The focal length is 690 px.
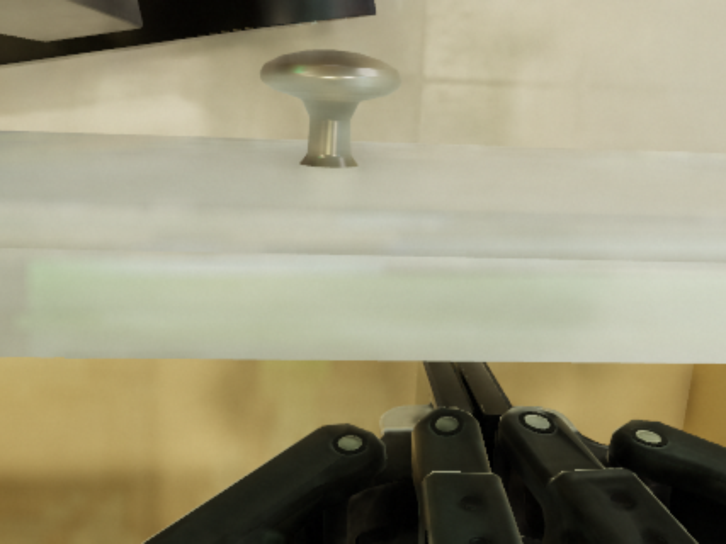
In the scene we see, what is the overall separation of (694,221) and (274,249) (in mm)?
61

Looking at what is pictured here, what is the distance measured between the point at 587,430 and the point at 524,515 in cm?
12.0

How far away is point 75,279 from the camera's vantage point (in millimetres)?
87

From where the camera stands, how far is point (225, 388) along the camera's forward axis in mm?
220

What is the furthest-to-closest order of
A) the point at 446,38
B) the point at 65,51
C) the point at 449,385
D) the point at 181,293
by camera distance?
the point at 446,38 > the point at 65,51 > the point at 449,385 > the point at 181,293

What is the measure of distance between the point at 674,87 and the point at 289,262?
39.47 inches

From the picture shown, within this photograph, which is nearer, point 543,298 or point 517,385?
point 543,298

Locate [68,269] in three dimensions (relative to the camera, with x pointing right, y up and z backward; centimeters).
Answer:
(-3.7, 0.0, -8.7)

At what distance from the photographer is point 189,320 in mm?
90

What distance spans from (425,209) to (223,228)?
0.029m

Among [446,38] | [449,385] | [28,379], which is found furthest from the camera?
[446,38]

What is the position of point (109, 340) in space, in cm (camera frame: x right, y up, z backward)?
(-3.3, -0.9, -8.9)

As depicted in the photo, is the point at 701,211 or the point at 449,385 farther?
the point at 449,385

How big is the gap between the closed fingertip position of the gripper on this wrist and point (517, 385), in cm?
6.5

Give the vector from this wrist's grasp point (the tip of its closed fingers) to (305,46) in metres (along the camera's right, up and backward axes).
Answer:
(-0.096, 0.324, -0.728)

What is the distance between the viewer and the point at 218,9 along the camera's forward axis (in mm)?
713

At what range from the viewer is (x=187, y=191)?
10.8 cm

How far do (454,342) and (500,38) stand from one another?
0.901 meters

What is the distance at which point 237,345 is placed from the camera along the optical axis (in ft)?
0.299

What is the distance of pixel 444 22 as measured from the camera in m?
0.907

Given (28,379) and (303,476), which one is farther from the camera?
(28,379)

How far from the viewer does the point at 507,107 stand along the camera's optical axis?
942 mm

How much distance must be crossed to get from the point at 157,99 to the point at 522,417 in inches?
34.21

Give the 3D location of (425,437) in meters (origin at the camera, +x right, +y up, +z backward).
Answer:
(0.011, -0.029, -0.121)

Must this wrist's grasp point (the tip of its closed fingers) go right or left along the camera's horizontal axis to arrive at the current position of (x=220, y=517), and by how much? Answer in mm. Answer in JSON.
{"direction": "left", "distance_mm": 40}

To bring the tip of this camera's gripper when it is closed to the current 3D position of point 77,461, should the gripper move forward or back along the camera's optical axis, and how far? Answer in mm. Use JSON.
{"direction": "forward", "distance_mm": 50}

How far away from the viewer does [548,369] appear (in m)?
0.228
